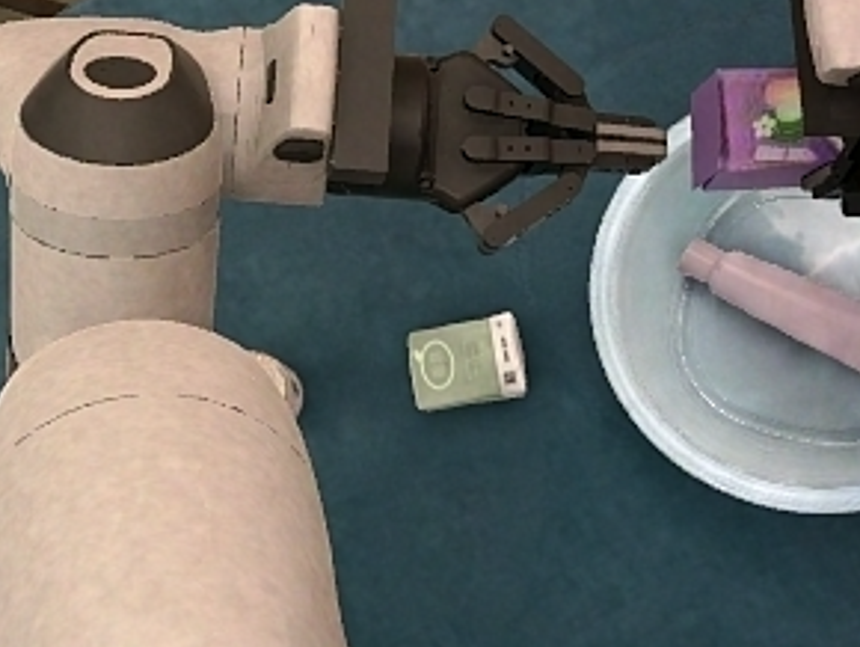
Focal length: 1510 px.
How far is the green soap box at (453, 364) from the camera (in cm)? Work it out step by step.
Physical span ≈ 7.4 cm
Opposite edges: (412, 371), (521, 353)
Span in the image = sqrt((521 - 412)^2 + (371 - 353)^2) = 110 px
Distance = focal length * physical span / span in the image = 1510 * 7.4 / 110 = 101.6 cm
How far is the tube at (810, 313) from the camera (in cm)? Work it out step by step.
Physical span ≈ 3.9 cm
Opposite edges: (798, 340), (825, 284)
Span in the image = sqrt((825 - 798)^2 + (340 - 284)^2) = 62 px
Distance = focal length * physical span / span in the image = 1510 * 3.9 / 62 = 95.0 cm
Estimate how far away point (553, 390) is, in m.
1.006
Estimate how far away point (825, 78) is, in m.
0.601
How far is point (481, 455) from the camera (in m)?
1.011
